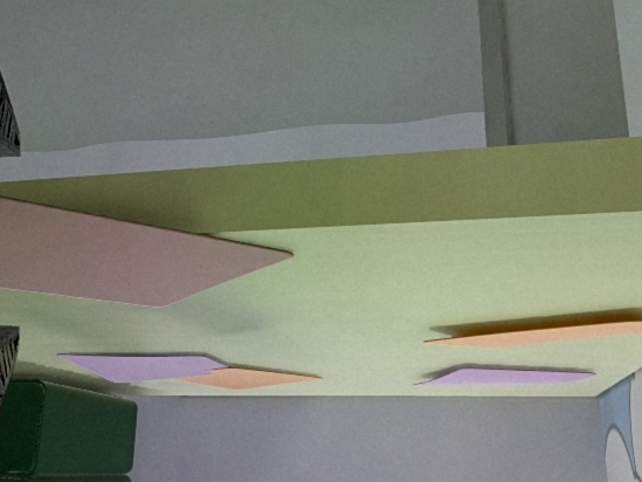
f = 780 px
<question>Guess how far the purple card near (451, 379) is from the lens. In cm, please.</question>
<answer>Roughly 54.7 cm.</answer>
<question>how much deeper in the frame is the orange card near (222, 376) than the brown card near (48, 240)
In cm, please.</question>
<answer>Close to 35.5 cm.</answer>
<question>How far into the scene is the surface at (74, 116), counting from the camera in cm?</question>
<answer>190.5 cm, roughly.</answer>
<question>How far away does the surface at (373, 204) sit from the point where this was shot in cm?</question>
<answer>I'd say 21.2 cm.</answer>
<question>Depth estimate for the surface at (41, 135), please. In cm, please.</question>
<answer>It's about 201.9 cm away.</answer>
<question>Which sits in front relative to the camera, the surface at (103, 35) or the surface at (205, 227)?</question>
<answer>The surface at (205, 227), I think.</answer>
